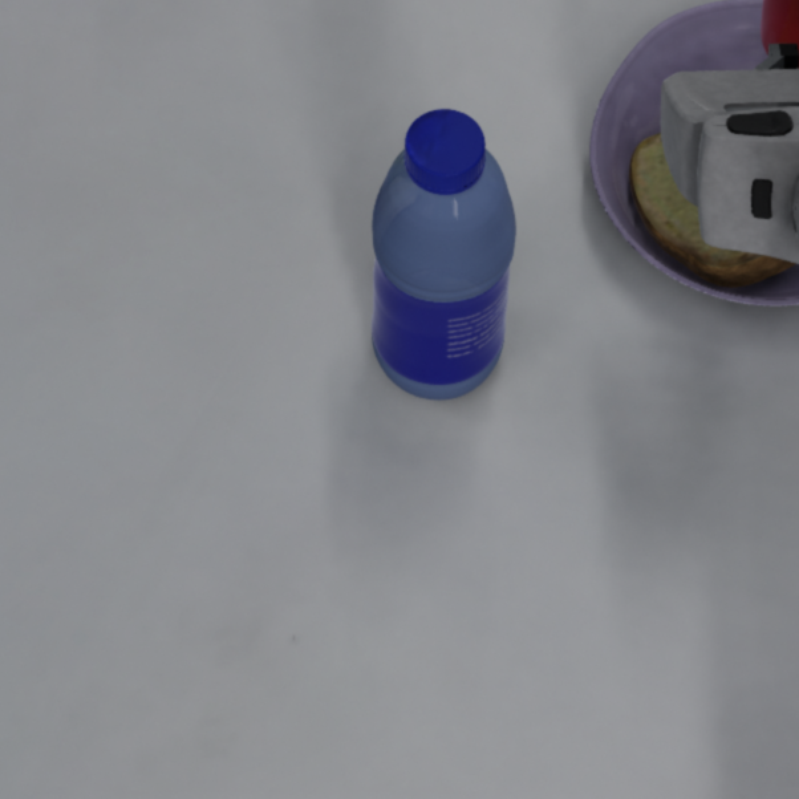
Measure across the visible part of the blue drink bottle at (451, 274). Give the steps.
True size ≈ 7.1 cm
Edge pixels: (373, 274), (509, 274)
Size in the image = 509 − 373 = 136 px
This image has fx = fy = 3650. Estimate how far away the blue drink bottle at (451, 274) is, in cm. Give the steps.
Depth = focal length × true size / size in the image = 3650 × 7.1 / 136 = 190.6 cm
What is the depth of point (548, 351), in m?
1.987
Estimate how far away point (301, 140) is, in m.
2.054
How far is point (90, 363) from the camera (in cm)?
198.4
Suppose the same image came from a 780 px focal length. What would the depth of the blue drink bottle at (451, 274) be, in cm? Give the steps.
Depth = focal length × true size / size in the image = 780 × 7.1 / 136 = 40.7 cm
